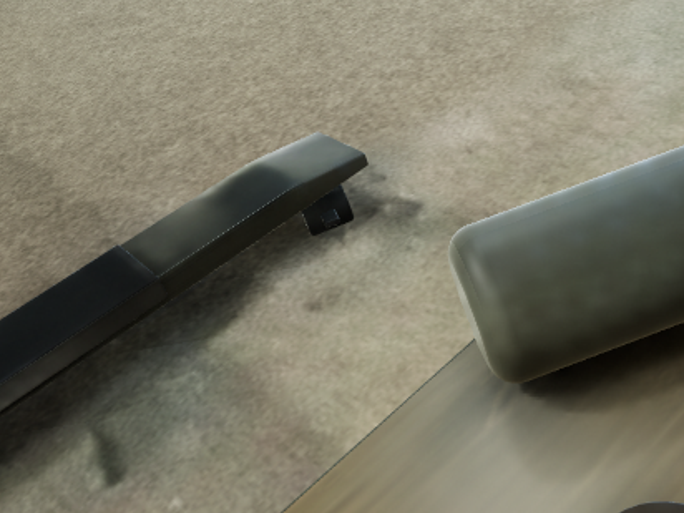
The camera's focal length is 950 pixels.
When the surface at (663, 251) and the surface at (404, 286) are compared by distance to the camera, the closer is the surface at (663, 251).
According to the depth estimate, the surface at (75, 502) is 70 cm from the camera.
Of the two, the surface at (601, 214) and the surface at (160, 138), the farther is the surface at (160, 138).
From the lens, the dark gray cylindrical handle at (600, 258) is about 15 cm away.
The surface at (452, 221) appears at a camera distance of 81 cm.
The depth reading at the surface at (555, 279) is 15 cm.
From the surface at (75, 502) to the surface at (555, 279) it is 62 cm.
